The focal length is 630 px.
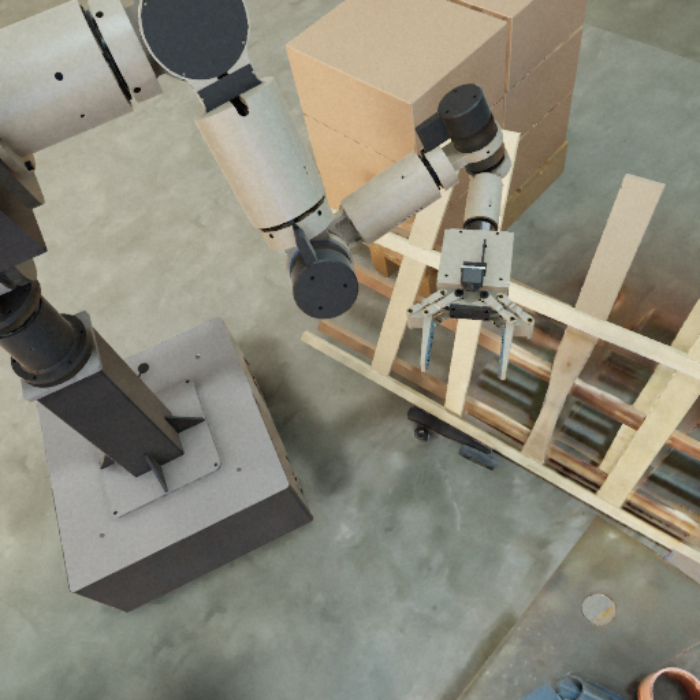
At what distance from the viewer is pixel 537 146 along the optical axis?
1.81 meters

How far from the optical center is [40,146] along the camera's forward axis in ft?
2.27

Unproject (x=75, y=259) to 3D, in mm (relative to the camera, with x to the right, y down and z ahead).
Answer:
(-944, -313, 2183)

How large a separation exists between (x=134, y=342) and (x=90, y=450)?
56.5 centimetres

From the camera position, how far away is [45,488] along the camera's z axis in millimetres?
1750

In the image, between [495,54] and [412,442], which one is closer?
[495,54]

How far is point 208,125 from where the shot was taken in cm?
66.0

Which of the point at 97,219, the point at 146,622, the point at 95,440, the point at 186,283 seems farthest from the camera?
the point at 97,219

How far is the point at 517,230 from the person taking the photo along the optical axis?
6.383 feet

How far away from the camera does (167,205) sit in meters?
2.25

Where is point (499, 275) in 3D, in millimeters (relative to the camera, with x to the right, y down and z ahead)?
(169, -84, 717)

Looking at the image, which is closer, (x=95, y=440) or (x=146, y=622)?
(x=95, y=440)

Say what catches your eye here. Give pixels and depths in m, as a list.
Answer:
- dark bar (428, 419): 1.650 m
- orange-brown pipe (691, 682): 0.603 m

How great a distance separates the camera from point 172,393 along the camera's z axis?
149.3cm

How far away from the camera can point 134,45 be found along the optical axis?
65.0cm

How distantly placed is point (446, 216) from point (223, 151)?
1.05 metres

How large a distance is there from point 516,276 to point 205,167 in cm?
120.1

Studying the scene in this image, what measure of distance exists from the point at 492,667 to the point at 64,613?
127.8 cm
